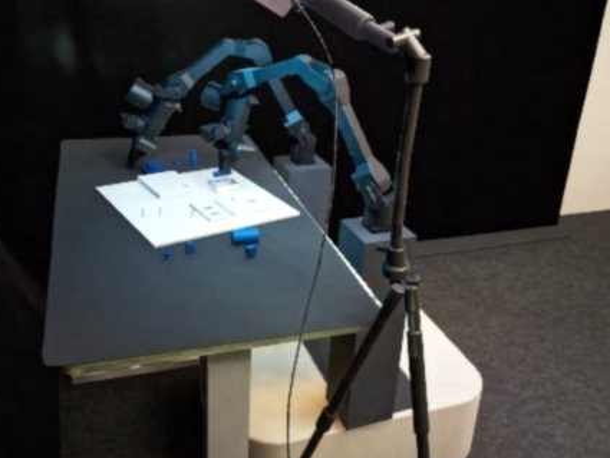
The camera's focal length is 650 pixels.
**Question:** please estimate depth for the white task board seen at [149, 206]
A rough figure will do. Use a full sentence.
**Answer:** In camera coordinates, the white task board seen at [149, 206] has a depth of 1.6 m.

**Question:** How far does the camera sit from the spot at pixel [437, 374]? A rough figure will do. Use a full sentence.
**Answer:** The spot at pixel [437, 374] has a depth from the camera of 2.0 m.

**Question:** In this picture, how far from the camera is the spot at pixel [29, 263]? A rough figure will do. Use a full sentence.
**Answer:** Seen from the camera, the spot at pixel [29, 263] lies at a depth of 2.8 m.

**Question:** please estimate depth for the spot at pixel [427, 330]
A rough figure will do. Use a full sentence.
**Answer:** By my estimate, the spot at pixel [427, 330] is 2.2 m from the camera.

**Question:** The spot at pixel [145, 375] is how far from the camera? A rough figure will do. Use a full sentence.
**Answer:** Measured from the camera, the spot at pixel [145, 375] is 2.4 m away.

